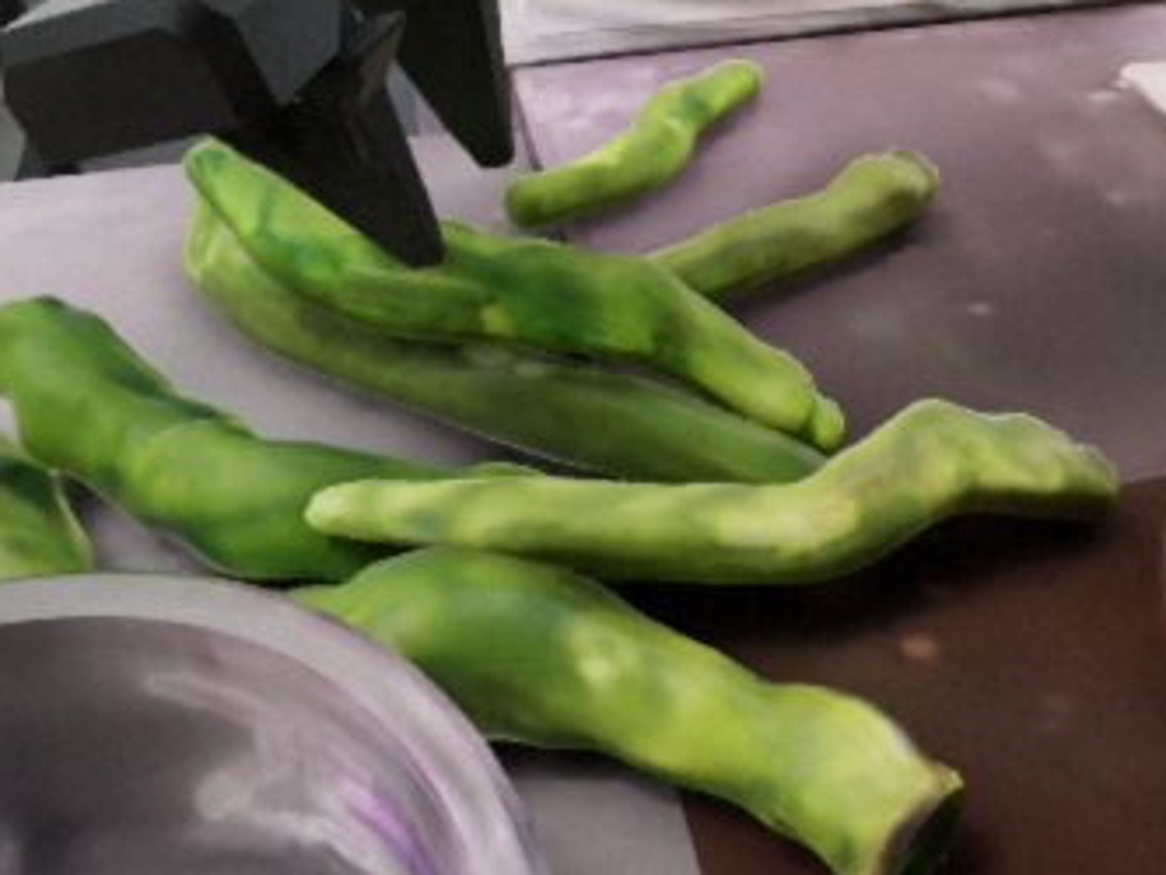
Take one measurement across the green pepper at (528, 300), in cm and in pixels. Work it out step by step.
True size ≈ 18.3 cm
Edge pixels: (217, 214), (812, 379)
Size in the image = √((812 - 217)² + (379 - 214)²) = 617 px
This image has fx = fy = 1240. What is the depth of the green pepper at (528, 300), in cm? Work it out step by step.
Distance = focal length × true size / size in the image = 1240 × 18.3 / 617 = 36.8 cm
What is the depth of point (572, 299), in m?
0.34
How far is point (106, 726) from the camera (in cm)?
24.8
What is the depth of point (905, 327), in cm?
42.2
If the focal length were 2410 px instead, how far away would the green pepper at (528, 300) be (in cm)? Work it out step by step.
Distance = focal length × true size / size in the image = 2410 × 18.3 / 617 = 71.5 cm
